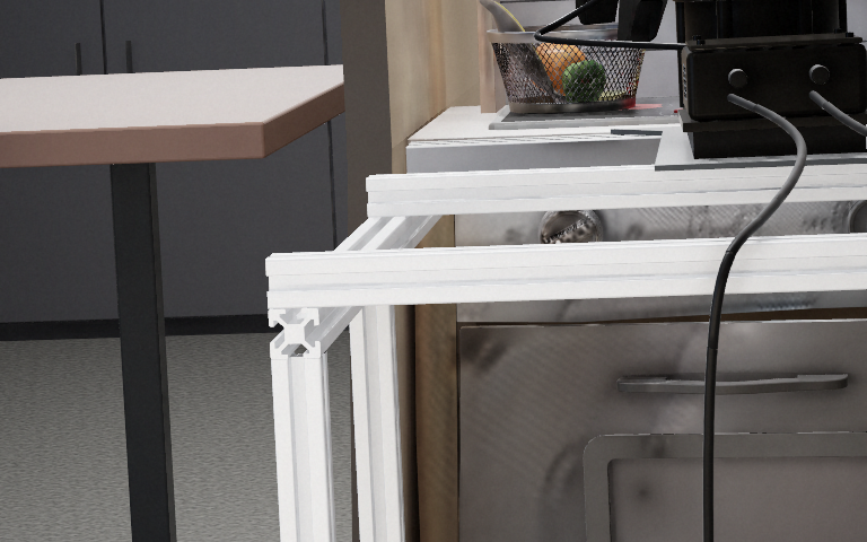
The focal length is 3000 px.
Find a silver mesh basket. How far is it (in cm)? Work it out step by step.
Location: (523, 104)
Edges: (500, 69), (640, 69)
Span in pixels = 640 - 500 = 140 px
Real span ≈ 9.6 cm
Distance = focal length · real span / span in pixels = 3000 · 9.6 / 140 = 205.7 cm
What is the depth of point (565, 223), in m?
1.816
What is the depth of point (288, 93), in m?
2.351
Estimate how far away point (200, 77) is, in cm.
264.4
